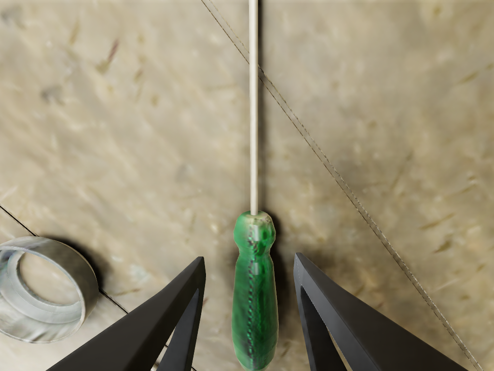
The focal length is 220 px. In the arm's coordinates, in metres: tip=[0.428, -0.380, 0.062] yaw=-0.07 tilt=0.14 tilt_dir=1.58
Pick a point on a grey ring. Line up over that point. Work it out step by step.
Grey ring: at (34, 312)
Spot straight below the gripper: (249, 250)
Error right in the picture: about -0.133 m
Error up in the picture: about -0.040 m
Picture right, in the arm's axes = (cos(yaw), sin(yaw)) = (cos(-0.07), sin(-0.07)) = (0.998, -0.070)
Picture up, in the arm's axes = (-sin(yaw), cos(yaw)) = (0.070, 0.998)
Move = error right * picture right + error up * picture up = -0.133 * (0.998, -0.070) + (-0.040) * (0.070, 0.998) = (-0.136, -0.031) m
Target = tip + move = (0.428, -0.380) + (-0.136, -0.031) = (0.292, -0.411) m
Distance to move = sqrt((-0.136)^2 + (-0.031)^2) = 0.139 m
Lined up to begin with (within 0.02 m)? 0.139 >= 0.02, so no
